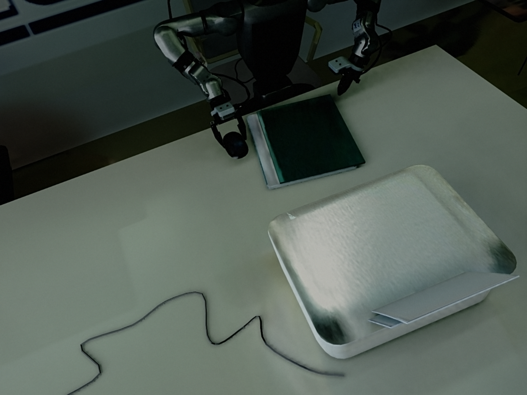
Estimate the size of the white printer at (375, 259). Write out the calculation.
Physical span: about 43.4 cm
Endpoints: (294, 294), (478, 216)
Span in pixels = sqrt((478 - 294)^2 + (294 - 216)^2) = 200 px
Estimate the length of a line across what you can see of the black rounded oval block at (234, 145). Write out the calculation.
Physical span: about 6.5 cm
Endpoints: (225, 150), (244, 140)
Span in pixels = sqrt((244 - 225)^2 + (150 - 140)^2) = 21 px
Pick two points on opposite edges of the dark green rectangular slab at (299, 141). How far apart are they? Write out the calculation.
Physical span: about 29.0 cm
Endpoints: (256, 152), (348, 129)
Span in pixels = sqrt((348 - 256)^2 + (152 - 129)^2) = 95 px
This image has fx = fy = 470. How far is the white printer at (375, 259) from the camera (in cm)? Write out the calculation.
Distance = focal length * physical span / span in pixels = 470 * 43.4 / 200 = 102.0 cm
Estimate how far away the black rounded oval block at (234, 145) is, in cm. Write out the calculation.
Distance = focal length * physical span / span in pixels = 470 * 6.5 / 21 = 145.5 cm
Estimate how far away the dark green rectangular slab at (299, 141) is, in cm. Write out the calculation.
Distance = focal length * physical span / span in pixels = 470 * 29.0 / 95 = 143.5 cm
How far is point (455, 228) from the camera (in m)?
1.009
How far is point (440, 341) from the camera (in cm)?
100.8
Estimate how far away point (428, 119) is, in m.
1.468
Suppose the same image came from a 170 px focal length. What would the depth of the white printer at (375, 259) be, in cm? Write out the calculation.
Distance = focal length * physical span / span in pixels = 170 * 43.4 / 200 = 36.9 cm
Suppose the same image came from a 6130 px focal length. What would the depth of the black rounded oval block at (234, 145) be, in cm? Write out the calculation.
Distance = focal length * physical span / span in pixels = 6130 * 6.5 / 21 = 1897.4 cm
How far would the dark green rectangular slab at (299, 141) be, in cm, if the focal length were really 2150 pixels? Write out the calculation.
Distance = focal length * physical span / span in pixels = 2150 * 29.0 / 95 = 656.3 cm
